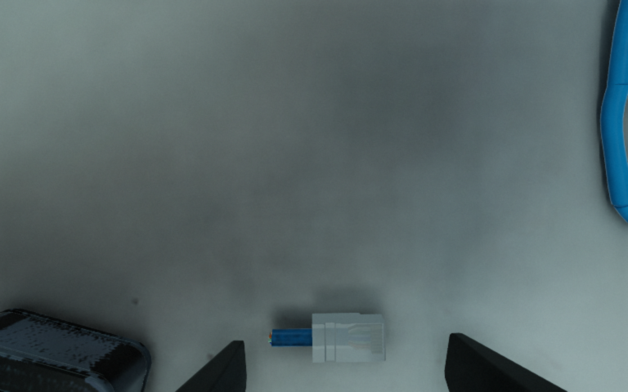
Tell me the end-effector-frame translation to point (571, 81).
Right by 73 mm, up by 72 mm, forward by 37 mm.
If the jaws kept going straight ahead, would they pass within 40 mm of point (153, 70)?
No.
whats the distance gripper tips -> point (100, 147)
97 mm.
